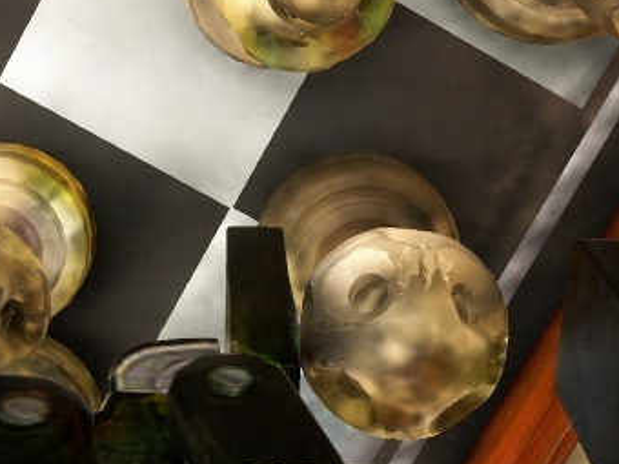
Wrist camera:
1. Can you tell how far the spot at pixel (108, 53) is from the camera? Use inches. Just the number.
7.9
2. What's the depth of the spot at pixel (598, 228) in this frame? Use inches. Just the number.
8.4
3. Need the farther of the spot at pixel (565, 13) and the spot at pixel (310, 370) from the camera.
spot at pixel (565, 13)
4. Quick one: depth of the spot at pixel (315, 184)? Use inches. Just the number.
7.8
